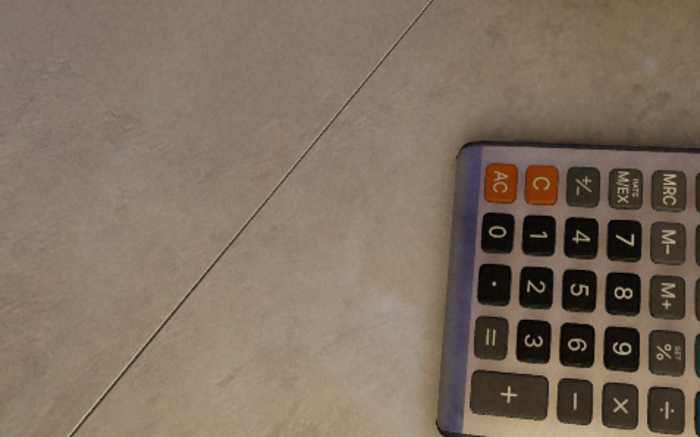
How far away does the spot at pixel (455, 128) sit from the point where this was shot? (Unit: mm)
Roughly 319 millimetres.
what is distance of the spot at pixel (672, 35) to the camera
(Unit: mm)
Roughly 315 millimetres.
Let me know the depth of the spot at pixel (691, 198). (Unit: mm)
Roughly 285 millimetres.
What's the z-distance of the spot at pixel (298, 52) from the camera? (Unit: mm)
Roughly 335 millimetres.
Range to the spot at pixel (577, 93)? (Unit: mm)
Roughly 315 millimetres.
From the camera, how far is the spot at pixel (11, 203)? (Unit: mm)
Roughly 338 millimetres.
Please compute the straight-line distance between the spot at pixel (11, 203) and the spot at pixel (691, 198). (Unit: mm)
Roughly 250 millimetres.
